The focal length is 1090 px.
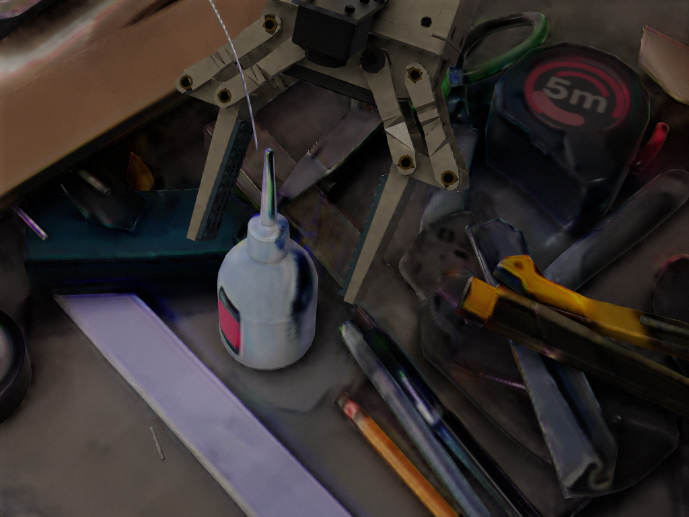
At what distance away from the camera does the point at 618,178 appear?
1.726ft

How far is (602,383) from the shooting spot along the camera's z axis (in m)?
0.46

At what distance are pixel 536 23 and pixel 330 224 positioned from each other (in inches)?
7.27

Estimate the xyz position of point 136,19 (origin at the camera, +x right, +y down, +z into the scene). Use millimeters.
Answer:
(-107, -123, 561)

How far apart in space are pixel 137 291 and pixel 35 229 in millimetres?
54

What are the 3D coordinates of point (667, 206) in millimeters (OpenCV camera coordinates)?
(160, -26, 539)

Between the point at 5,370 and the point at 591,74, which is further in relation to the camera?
the point at 591,74

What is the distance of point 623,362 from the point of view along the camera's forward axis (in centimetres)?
45.0

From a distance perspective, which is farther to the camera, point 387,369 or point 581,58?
point 581,58

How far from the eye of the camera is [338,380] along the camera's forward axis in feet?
1.58

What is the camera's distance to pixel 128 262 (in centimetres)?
49.8

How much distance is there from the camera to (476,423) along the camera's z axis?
459 millimetres

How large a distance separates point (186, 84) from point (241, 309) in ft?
0.32

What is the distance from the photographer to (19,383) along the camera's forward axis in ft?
1.50

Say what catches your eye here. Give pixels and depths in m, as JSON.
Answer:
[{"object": "black tape measure", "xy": [554, 136], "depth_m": 0.532}, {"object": "black pen", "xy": [393, 367], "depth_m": 0.471}, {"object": "white plastic strip", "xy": [151, 351], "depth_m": 0.481}, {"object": "white glue bottle", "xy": [286, 282], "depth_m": 0.446}, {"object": "grey metal blade", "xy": [346, 134], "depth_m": 0.556}]

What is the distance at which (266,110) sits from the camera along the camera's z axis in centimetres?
58.8

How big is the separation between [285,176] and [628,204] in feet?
0.56

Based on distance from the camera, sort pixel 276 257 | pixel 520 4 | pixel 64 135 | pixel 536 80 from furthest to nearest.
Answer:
1. pixel 520 4
2. pixel 536 80
3. pixel 64 135
4. pixel 276 257
